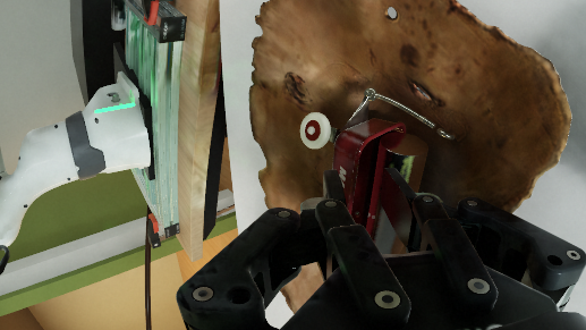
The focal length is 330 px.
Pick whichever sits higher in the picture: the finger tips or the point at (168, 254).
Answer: the finger tips
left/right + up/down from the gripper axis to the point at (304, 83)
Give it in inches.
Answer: left 1.0, up 1.7
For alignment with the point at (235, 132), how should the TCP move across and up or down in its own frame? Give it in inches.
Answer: left 4.2, down 1.3
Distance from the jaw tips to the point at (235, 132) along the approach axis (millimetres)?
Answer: 231
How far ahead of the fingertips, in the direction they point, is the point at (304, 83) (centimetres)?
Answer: 7.7
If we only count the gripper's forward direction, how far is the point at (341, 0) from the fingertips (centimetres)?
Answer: 3.2
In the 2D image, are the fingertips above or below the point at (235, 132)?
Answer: below
